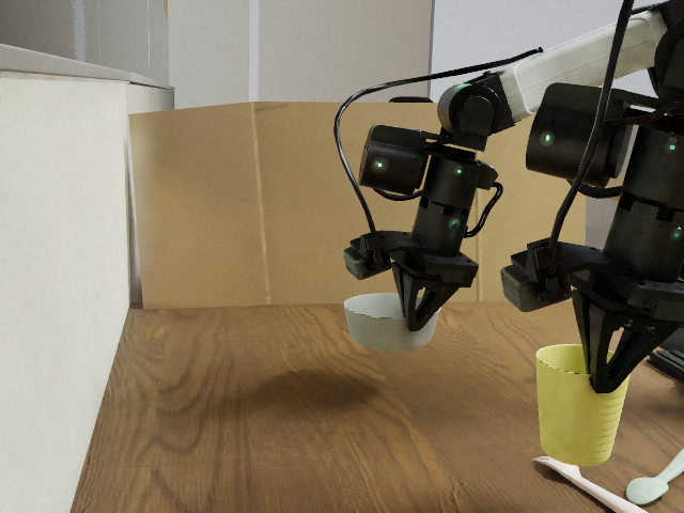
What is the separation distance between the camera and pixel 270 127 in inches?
52.20

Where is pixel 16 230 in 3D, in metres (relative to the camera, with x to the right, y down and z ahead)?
(-0.201, -0.016, 0.482)

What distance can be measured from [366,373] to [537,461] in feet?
1.00

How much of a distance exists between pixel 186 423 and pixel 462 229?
372 millimetres

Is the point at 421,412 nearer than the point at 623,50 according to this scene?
No

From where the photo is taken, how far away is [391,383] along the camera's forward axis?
1008mm

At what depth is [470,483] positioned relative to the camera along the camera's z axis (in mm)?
749

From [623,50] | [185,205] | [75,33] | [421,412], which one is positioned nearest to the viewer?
[623,50]

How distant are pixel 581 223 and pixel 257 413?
79.2 cm

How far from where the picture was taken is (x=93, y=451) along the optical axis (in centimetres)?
79.2

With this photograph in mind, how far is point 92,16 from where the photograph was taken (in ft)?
3.77

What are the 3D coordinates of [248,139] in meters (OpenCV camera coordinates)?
(-0.158, -0.198, 1.320)

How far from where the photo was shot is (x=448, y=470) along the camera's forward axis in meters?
0.77

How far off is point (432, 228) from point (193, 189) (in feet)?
1.89

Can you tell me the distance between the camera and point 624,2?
427 millimetres

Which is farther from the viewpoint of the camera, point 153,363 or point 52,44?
point 153,363

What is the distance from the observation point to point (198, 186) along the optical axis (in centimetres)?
130.1

